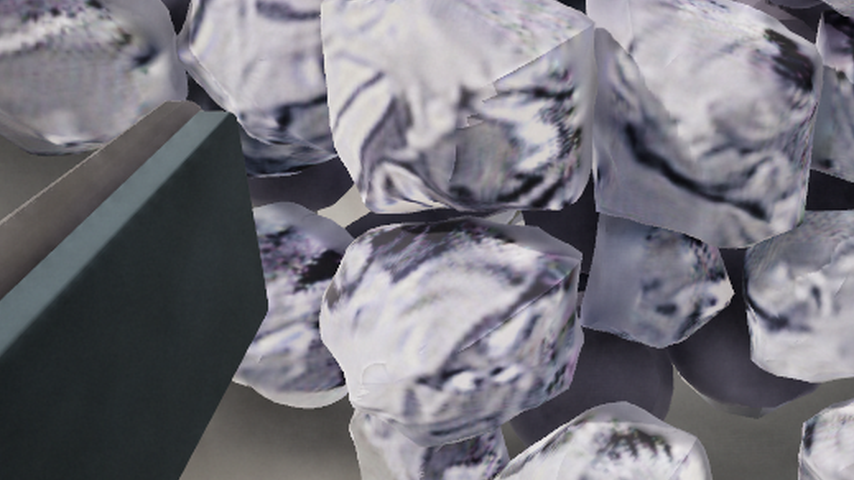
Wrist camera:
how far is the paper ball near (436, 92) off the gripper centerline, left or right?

17 millimeters left.

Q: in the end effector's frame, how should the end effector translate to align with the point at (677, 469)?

18 millimeters right; 58 millimeters down.

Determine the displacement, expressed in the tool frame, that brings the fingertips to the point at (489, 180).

10 millimeters left; 13 millimeters down; 38 millimeters forward.

